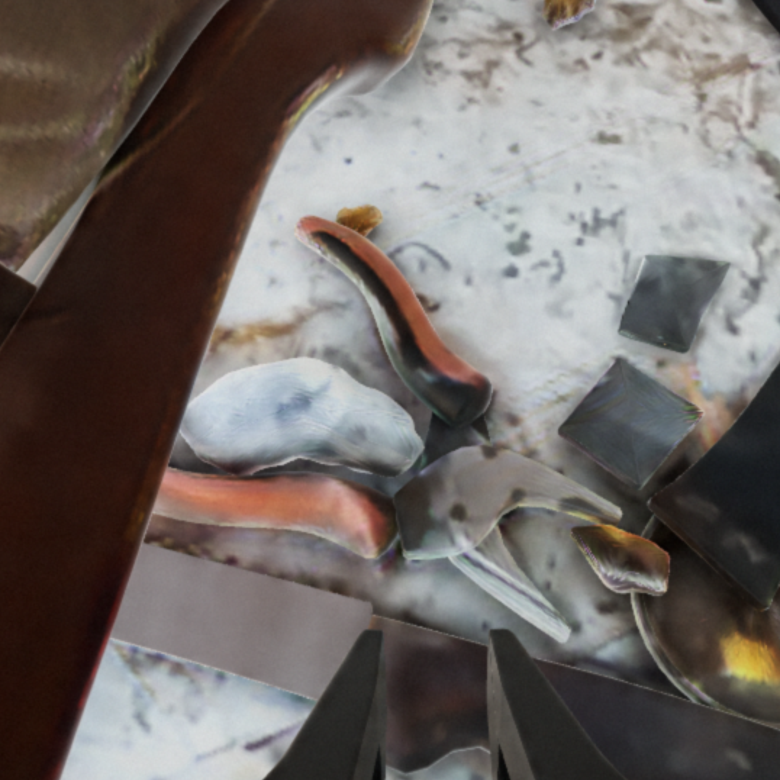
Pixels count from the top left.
Align with the dark grey scrap near (671, 292): left or right?
right
To point the jaws dead-on at the point at (640, 687), how much should they move horizontally and vertically in the end effector's frame?
right by 5.7 cm, then down by 7.2 cm
What translation, sideways and vertical only, points the jaws at the point at (35, 209)?
left by 8.7 cm, then up by 4.7 cm
Measure the sideways offset of the black strap near (754, 484) from the jaws.
right by 9.7 cm
What is the remaining forward travel for the fingers to reach the black strap near (754, 484)?
10.8 cm
